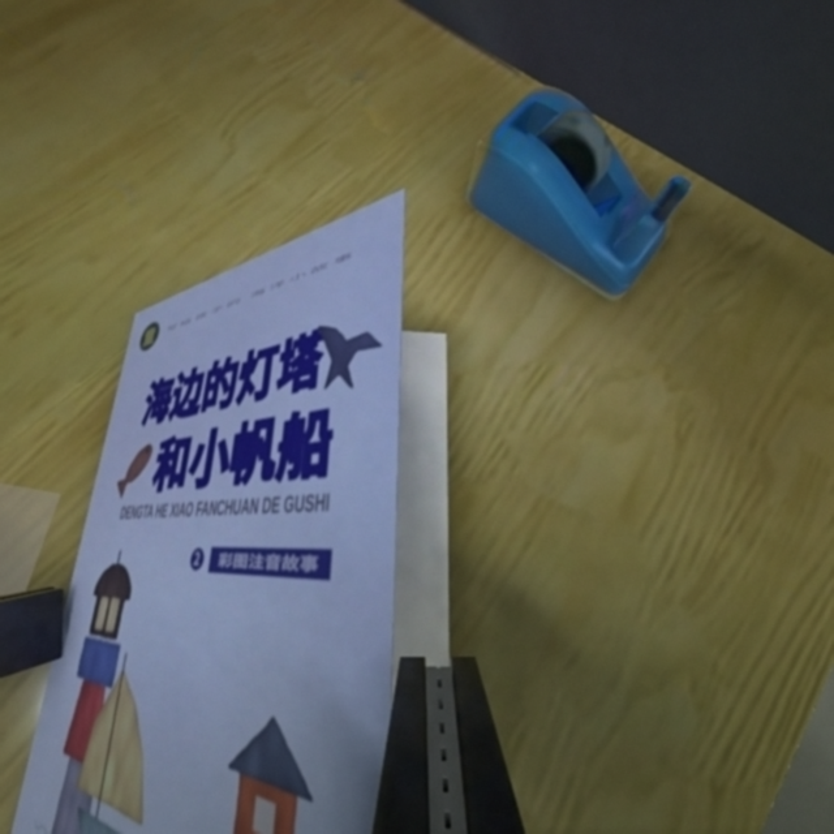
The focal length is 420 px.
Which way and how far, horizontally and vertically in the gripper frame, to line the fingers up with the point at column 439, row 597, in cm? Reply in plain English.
The in-plane displacement from the gripper axis to the point at column 439, row 597 amounts to 0.5 centimetres to the right and 3.8 centimetres down.
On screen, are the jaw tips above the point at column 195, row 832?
Yes.
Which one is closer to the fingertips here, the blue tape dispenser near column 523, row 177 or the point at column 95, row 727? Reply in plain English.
The point at column 95, row 727, it's closer.
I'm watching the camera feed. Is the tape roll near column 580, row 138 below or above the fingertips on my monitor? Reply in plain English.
The tape roll near column 580, row 138 appears above the fingertips in the shot.
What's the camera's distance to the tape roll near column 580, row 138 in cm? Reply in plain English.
Looks like 19.1 centimetres.
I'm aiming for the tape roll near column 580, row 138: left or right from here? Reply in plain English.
My answer: right.
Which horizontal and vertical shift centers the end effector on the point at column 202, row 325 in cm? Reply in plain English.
Jog 8.6 centimetres to the left and 7.0 centimetres up.
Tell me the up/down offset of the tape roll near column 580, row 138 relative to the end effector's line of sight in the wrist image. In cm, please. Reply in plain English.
Estimate: 15.2 centimetres up.
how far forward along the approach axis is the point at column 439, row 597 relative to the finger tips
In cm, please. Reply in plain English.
Around 8.6 centimetres forward.
